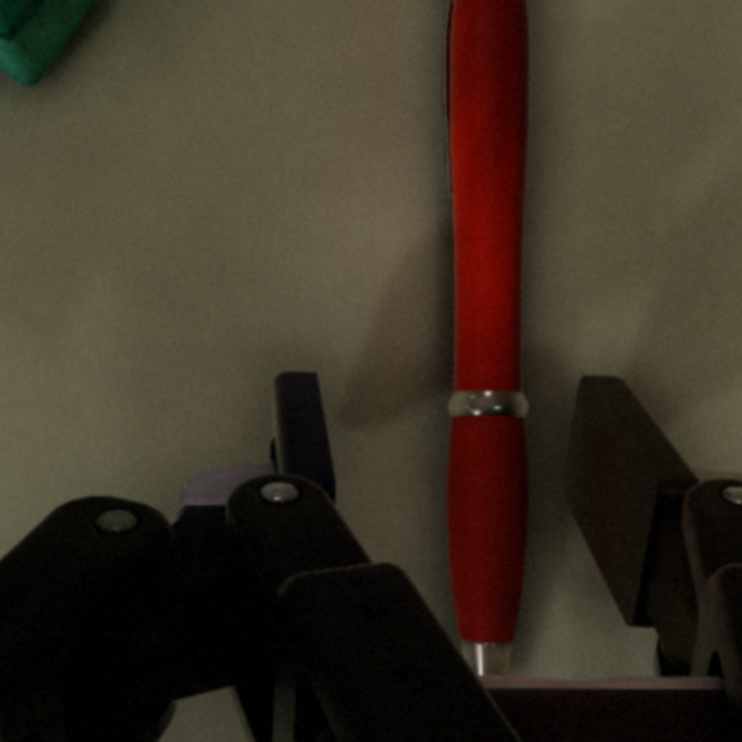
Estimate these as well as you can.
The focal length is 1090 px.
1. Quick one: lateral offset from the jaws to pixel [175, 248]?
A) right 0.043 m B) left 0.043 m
B
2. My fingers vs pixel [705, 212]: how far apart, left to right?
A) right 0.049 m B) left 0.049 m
A
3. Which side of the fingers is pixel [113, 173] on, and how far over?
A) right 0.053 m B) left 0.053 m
B
